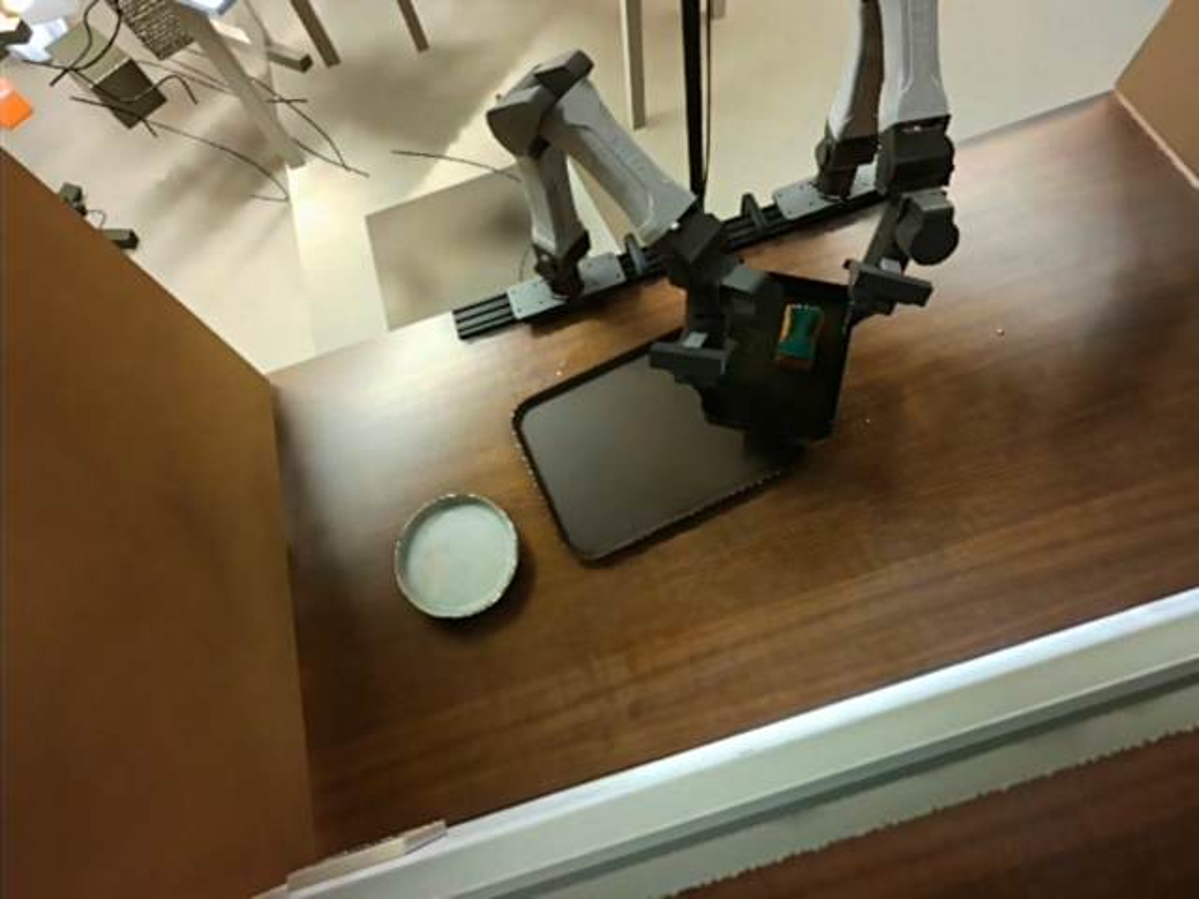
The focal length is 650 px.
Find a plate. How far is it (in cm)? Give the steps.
Pixel: (444, 572)
Edges: (455, 494), (455, 616)
Size in pixels = 616 - 494 = 122 px
Real size: about 18.4 cm
Distance = focal length * real size / size in pixels = 650 * 18.4 / 122 = 98.0 cm
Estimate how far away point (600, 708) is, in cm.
90.5
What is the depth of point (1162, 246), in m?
1.052
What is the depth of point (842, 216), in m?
1.155
